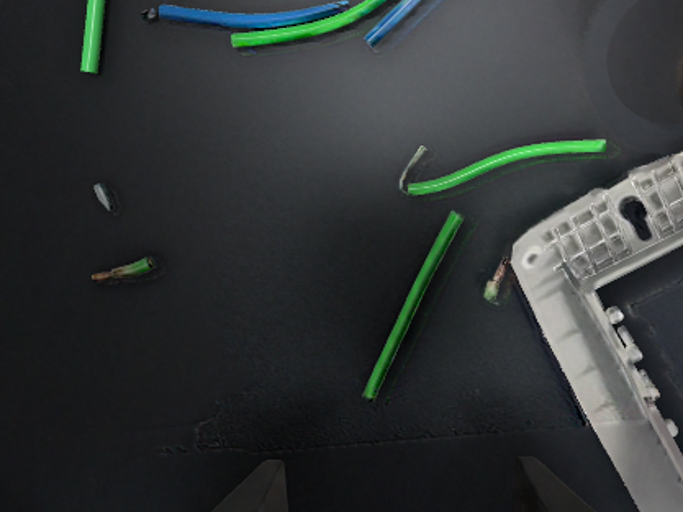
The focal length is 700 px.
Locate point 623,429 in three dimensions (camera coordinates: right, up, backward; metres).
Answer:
(0.076, -0.047, -0.185)

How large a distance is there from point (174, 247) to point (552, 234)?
3.87 inches

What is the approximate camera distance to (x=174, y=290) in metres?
0.19

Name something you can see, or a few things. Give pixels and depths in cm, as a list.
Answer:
- green wire offcut (438, 254): 17.9 cm

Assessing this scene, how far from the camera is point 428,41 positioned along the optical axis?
174mm

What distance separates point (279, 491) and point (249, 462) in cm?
9.3

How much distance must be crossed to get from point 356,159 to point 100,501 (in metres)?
0.12

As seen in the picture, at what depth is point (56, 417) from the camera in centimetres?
19.9

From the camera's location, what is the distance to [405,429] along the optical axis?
193 mm

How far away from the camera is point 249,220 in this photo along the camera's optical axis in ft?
0.61

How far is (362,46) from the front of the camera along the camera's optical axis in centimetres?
17.6

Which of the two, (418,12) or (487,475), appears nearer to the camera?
(418,12)

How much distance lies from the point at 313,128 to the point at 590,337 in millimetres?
91

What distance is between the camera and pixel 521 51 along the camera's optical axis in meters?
0.17

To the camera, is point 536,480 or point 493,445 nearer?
point 536,480

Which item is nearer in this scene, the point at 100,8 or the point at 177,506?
the point at 100,8

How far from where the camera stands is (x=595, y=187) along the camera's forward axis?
17.8cm

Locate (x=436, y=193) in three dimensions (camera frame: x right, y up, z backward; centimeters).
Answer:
(2.5, 1.6, -18.1)
